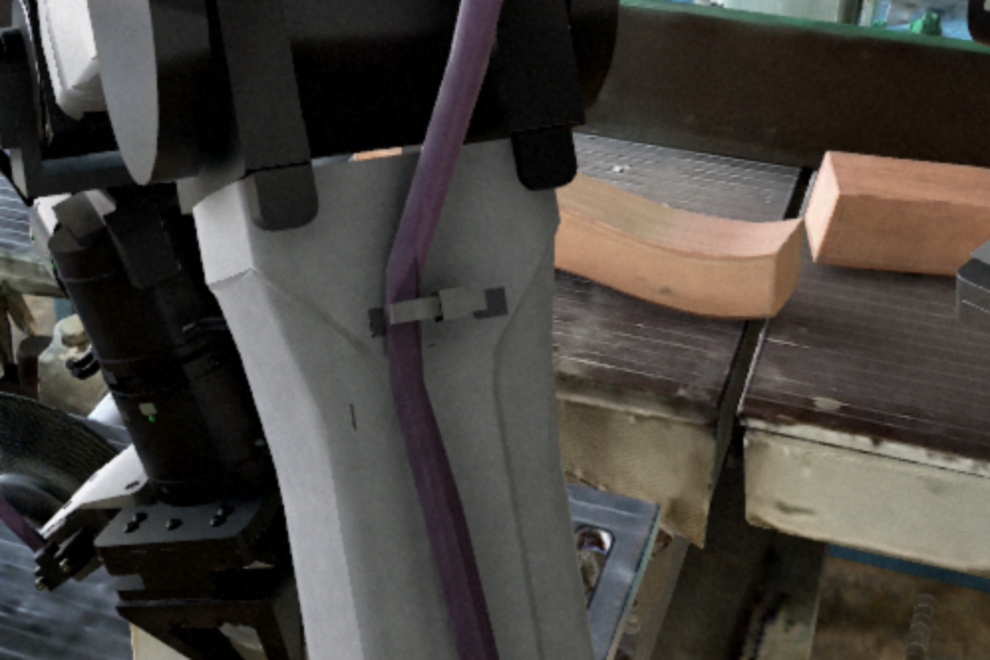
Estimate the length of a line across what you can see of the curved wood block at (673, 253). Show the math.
True size ≈ 5.8 cm
Edges: (662, 305), (682, 211)
Apparent size = √((682 − 662)² + (305 − 211)²) = 96 px
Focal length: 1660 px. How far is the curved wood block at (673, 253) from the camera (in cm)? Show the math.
Depth = focal length × true size ÷ apparent size = 1660 × 5.8 ÷ 96 = 100.3 cm
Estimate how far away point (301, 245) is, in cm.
29.7
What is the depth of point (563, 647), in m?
0.307
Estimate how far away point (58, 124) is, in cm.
52.7
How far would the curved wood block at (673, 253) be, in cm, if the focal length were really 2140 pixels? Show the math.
Depth = focal length × true size ÷ apparent size = 2140 × 5.8 ÷ 96 = 129.3 cm
